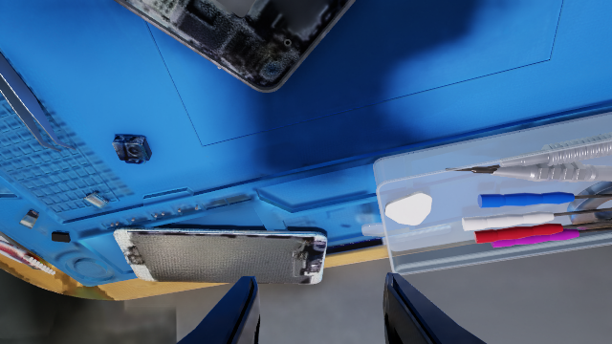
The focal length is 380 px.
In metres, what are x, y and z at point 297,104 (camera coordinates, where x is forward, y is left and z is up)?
(0.198, 0.004, 0.035)

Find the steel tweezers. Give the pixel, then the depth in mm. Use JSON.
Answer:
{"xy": [26, 99], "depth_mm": 184}

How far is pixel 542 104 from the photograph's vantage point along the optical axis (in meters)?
0.199

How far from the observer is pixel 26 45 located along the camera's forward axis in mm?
173

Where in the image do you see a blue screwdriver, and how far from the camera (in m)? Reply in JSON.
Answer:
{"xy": [488, 199], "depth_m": 0.231}

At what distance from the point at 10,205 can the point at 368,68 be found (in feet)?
0.807

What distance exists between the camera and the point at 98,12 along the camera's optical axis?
163mm

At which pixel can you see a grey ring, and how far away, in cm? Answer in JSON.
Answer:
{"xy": [577, 205], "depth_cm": 23.7}

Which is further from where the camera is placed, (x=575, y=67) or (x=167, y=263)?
(x=167, y=263)

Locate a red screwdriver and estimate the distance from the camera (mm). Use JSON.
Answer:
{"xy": [540, 230], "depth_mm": 250}

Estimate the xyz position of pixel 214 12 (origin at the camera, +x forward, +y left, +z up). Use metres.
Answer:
(0.158, 0.038, 0.067)

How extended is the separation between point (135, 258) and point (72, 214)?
0.176 feet

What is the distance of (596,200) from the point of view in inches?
9.14

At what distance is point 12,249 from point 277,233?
0.633ft

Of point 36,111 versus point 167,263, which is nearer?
point 36,111

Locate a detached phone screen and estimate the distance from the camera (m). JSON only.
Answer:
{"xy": [283, 265], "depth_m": 0.295}

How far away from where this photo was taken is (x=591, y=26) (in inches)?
6.67

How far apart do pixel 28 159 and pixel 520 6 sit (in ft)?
0.888

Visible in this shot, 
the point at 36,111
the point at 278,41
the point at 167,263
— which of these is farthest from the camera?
the point at 167,263

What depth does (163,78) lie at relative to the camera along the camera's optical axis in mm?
186

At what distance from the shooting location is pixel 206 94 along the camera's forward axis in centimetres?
19.3

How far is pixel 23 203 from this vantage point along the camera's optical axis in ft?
0.809

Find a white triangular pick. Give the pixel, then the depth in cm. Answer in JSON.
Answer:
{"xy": [404, 209], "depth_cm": 24.3}
